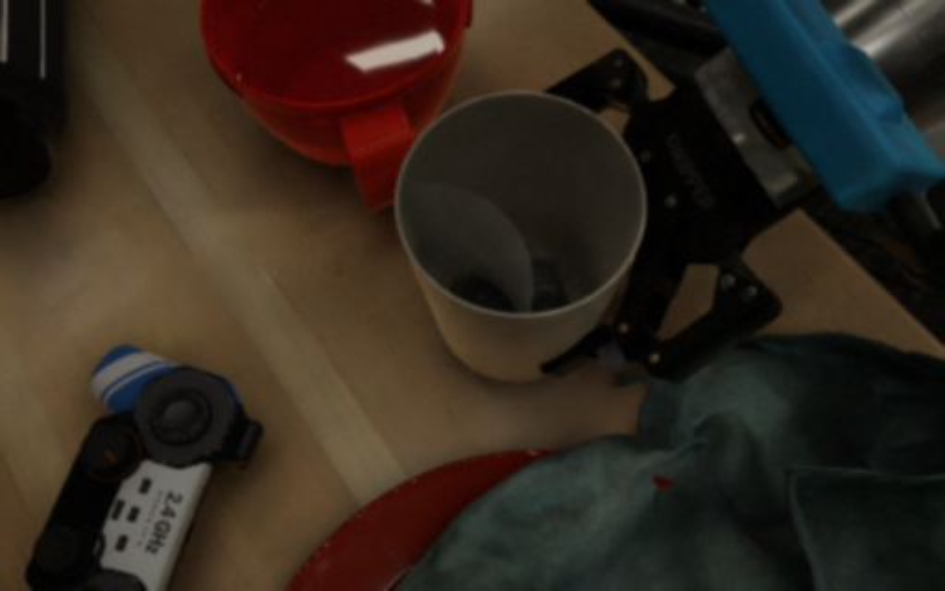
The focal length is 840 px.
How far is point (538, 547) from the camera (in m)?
0.361
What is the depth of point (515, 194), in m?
0.410
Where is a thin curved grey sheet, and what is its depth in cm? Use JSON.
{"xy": [467, 246], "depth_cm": 37.4}
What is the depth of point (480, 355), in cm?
37.6
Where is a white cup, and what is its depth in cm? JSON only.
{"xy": [554, 172], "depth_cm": 38.6}
